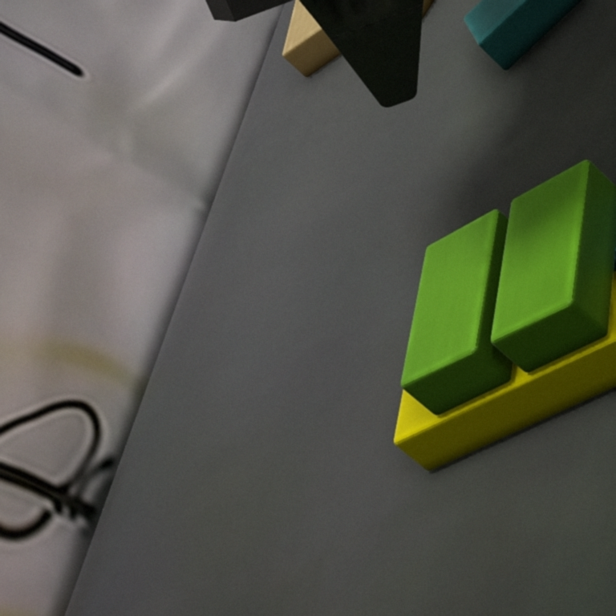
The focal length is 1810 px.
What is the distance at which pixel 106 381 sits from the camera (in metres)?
0.683

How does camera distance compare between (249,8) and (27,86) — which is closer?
(249,8)

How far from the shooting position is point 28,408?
0.662 meters

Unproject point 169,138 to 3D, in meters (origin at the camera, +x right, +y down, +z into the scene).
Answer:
(-0.058, -0.071, 0.760)

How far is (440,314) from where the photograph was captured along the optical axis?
500mm

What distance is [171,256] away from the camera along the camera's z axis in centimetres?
72.8

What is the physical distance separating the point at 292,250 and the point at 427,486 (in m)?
0.178

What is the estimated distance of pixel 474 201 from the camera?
0.593 m

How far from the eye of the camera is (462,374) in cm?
48.4

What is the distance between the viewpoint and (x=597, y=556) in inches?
17.39

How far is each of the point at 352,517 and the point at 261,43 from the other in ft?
1.106

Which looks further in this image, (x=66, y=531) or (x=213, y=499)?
(x=66, y=531)

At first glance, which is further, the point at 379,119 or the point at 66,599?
the point at 379,119

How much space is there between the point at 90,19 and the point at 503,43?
22.9 cm

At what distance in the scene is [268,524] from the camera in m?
0.564

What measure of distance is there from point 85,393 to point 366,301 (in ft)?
0.425

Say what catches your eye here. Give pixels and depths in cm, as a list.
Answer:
- green block [565, 311]: 46.0 cm

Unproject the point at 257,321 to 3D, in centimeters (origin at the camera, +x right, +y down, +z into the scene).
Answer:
(-1.8, 0.5, 65.7)
